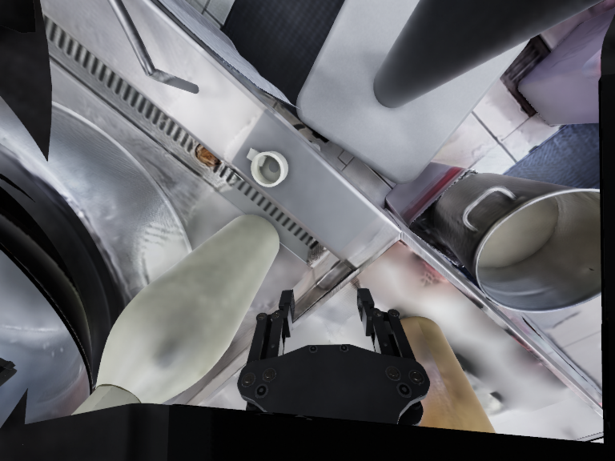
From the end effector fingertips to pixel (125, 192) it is 32.2 cm.
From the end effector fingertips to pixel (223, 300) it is 8.9 cm.
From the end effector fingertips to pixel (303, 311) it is 17.9 cm.
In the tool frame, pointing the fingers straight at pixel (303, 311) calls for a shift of 2.5 cm to the left and 13.3 cm down.
